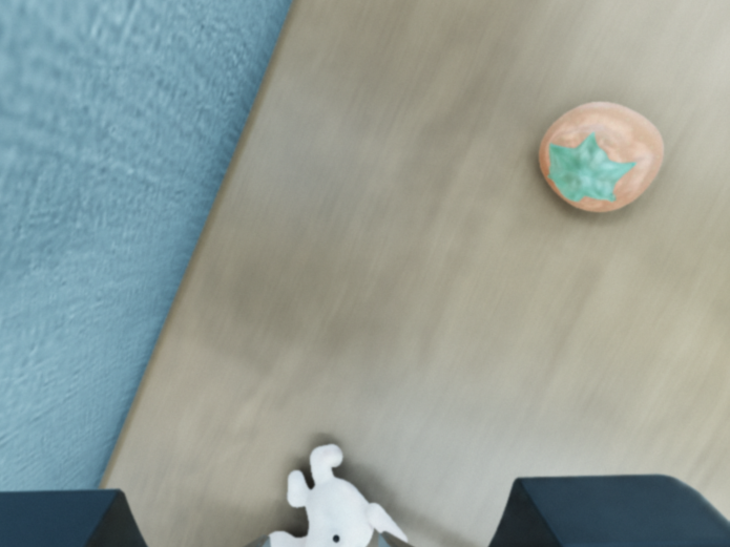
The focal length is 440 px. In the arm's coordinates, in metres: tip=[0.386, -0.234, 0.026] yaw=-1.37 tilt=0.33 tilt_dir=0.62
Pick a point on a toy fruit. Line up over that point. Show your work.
Toy fruit: at (614, 165)
Where the gripper would land: (344, 449)
Gap right in the picture ≈ 0.105 m
Gap up in the picture ≈ 0.127 m
Picture right, in the arm's axes = (cos(yaw), sin(yaw)) = (cos(-1.37), sin(-1.37)) = (0.199, -0.980)
Picture up, in the arm's axes = (-sin(yaw), cos(yaw)) = (0.980, 0.199)
Move = gap right × picture right + gap up × picture up = 0.105 × (0.199, -0.980) + 0.127 × (0.980, 0.199) = (0.145, -0.078) m
Goal = tip + move = (0.386, -0.234) + (0.145, -0.078) = (0.531, -0.312) m
Distance to move = √(0.145² + (-0.078)²) = 0.165 m
Lined up already (within 0.02 m)? 0.165 ≥ 0.02, so no
